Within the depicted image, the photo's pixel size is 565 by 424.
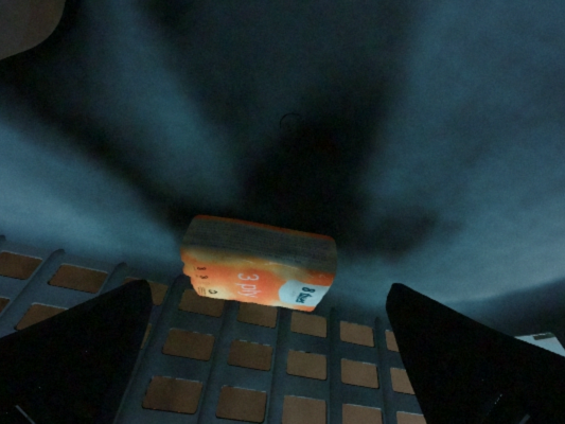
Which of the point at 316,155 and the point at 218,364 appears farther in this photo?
the point at 218,364

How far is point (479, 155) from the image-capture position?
7.1cm

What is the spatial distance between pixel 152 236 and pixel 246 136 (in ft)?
0.326

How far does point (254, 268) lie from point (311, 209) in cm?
3.7

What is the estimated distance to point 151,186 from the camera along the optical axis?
0.097 metres

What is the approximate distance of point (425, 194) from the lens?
8.6 cm

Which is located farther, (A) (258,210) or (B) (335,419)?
(B) (335,419)

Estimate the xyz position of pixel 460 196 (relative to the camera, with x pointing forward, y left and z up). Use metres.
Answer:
(0.085, -0.068, 0.006)

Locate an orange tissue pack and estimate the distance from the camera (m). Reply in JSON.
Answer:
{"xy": [299, 274], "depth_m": 0.096}

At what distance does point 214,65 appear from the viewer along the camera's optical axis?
0.058m

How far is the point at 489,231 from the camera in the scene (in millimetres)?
99

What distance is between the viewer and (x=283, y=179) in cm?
8.7

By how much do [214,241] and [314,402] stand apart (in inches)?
8.18

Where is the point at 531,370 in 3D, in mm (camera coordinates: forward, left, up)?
(44, -48, -31)

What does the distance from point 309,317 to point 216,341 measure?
0.143 metres

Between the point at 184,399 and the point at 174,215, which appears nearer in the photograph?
the point at 174,215

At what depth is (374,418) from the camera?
22.6 centimetres

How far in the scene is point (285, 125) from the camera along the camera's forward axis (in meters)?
0.069
